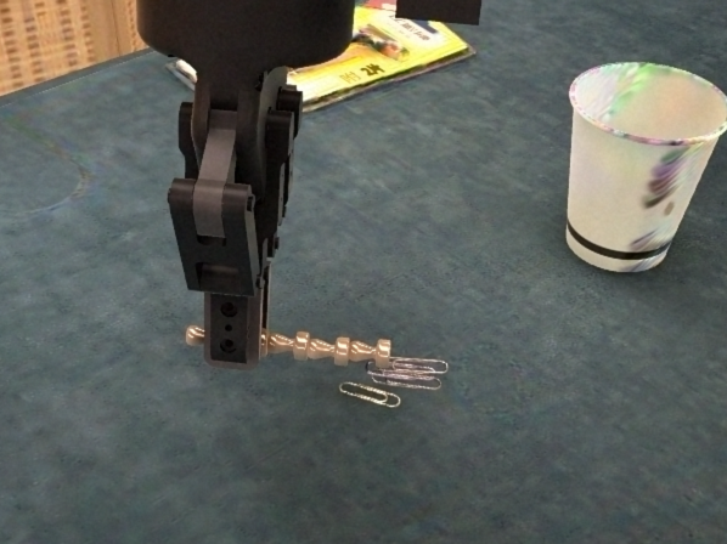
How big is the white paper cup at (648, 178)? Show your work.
Physical size: about 10.6 cm
Opposite edges: (647, 269), (651, 63)
Size in pixels = sqrt((651 - 647)^2 + (269 - 63)^2) = 206 px
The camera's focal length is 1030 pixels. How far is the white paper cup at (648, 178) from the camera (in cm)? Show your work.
Depth = focal length * physical size / size in pixels = 1030 * 10.6 / 206 = 53.0 cm
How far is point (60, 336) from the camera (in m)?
0.498
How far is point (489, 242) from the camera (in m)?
0.560
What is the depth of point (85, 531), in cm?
41.2
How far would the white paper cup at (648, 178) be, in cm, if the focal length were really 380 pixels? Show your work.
Depth = focal length * physical size / size in pixels = 380 * 10.6 / 206 = 19.6 cm
